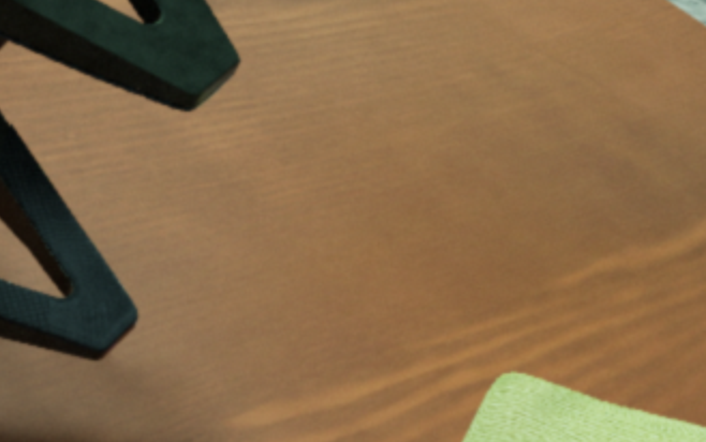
Operator: Give me the range from the camera to the spot at pixel (378, 207). Report lengths in millimetres.
Robot: Approx. 524 millimeters.
Operator: Give me the range from the camera to the spot at pixel (597, 129). Report lengths in millimetres.
Robot: Approx. 631 millimeters.
Operator: Give me the range from the camera to the spot at pixel (48, 187). Report lengths in millimetres.
Robot: Approx. 336 millimeters.
Operator: Give me the range from the camera to the spot at pixel (668, 393). Report lengths in millimetres.
Robot: Approx. 488 millimeters.
Operator: Give me the range from the camera to the spot at pixel (138, 168). Report lengths in millimetres.
Robot: Approx. 495 millimeters.
Operator: Give me the range from the camera to the spot at pixel (106, 350). Report lengths in millimetres.
Robot: Approx. 314 millimeters.
Operator: Where along the depth axis is the spot at pixel (629, 232), counting from the camera? Report lengths in millimetres.
Robot: Approx. 567 millimeters.
Operator: How far is the spot at pixel (378, 207) to the spot at pixel (48, 187)? Report lengths in millimetres.
Robot: Approx. 204 millimeters.
